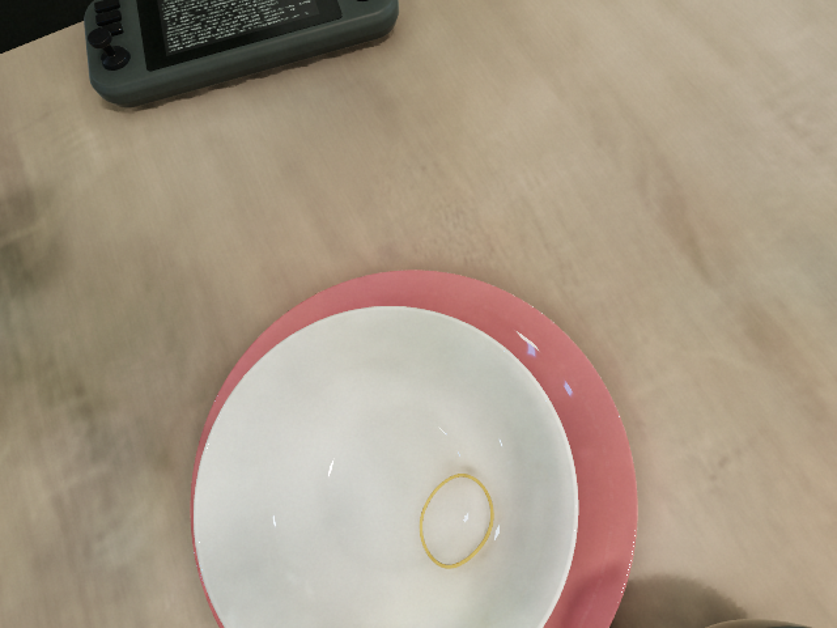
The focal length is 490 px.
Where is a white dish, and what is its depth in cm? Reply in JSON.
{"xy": [343, 398], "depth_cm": 26.3}
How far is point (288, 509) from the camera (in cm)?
24.5
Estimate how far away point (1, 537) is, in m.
0.266
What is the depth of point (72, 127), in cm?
35.6
